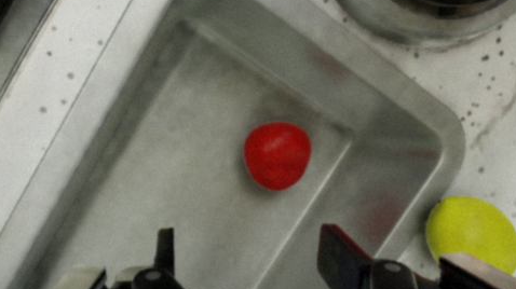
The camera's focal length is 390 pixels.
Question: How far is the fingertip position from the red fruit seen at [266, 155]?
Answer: 7.4 cm.

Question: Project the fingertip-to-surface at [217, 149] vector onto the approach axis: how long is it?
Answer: 9.4 cm.

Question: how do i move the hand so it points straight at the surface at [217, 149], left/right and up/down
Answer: Left 0.4 cm / up 2.1 cm.

